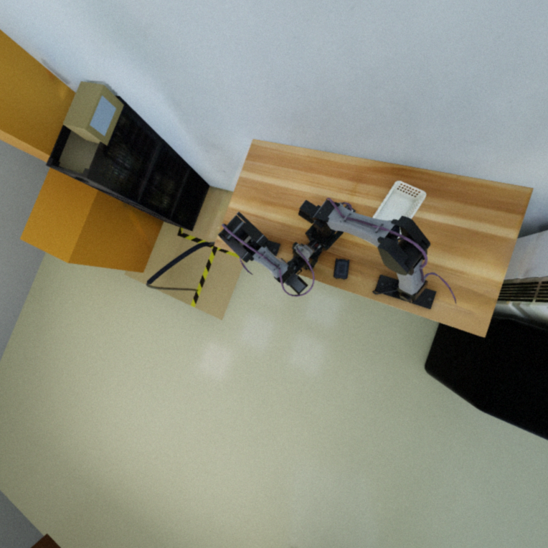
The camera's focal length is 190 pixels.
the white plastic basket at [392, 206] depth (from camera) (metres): 0.8
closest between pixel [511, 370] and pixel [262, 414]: pixel [511, 370]
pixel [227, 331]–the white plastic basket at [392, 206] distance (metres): 1.5
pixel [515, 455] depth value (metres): 1.2
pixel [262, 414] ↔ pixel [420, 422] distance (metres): 1.1
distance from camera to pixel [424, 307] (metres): 0.8
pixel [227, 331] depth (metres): 1.7
